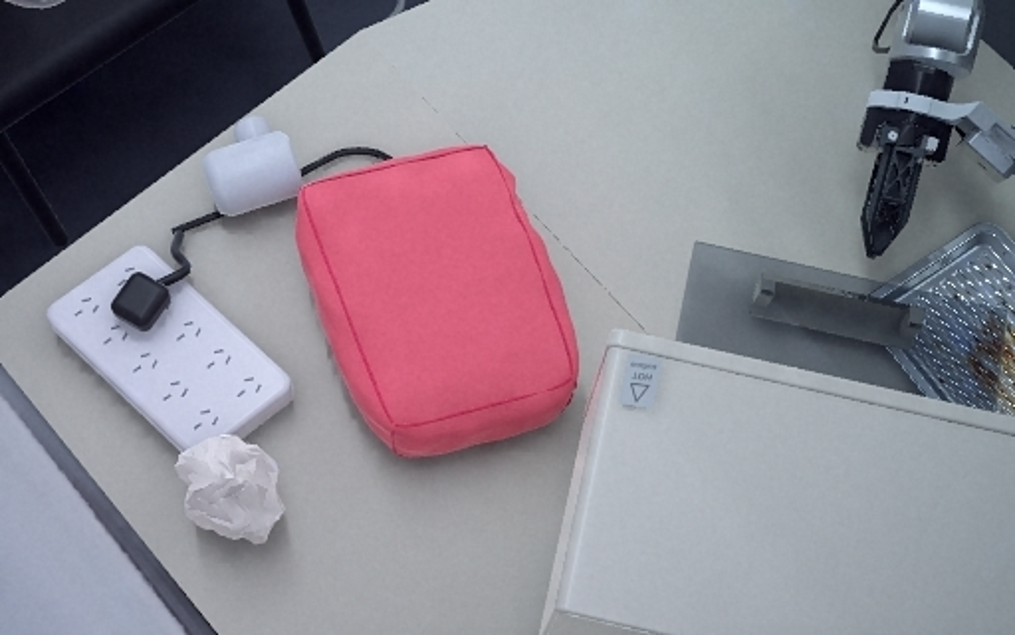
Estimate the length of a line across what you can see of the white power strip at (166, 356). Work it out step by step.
True span ≈ 9.1 cm
Edges: (118, 392), (222, 315)
Apparent span = √((222 - 118)² + (392 - 315)²) = 129 px
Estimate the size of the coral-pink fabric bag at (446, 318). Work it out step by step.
True span ≈ 22.1 cm
Edges: (391, 159), (489, 442)
Apparent span = √((489 - 391)² + (442 - 159)²) = 299 px
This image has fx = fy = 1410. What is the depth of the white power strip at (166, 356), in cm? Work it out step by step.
Depth = focal length × true span / apparent span = 1410 × 9.1 / 129 = 99.5 cm
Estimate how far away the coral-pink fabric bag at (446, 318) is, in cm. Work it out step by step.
Depth = focal length × true span / apparent span = 1410 × 22.1 / 299 = 104.2 cm
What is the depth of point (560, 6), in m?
1.160
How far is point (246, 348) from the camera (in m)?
1.011
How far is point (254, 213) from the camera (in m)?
1.080
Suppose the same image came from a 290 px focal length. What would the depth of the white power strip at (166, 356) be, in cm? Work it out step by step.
Depth = focal length × true span / apparent span = 290 × 9.1 / 129 = 20.5 cm
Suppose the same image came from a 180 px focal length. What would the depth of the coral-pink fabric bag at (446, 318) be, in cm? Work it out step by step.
Depth = focal length × true span / apparent span = 180 × 22.1 / 299 = 13.3 cm
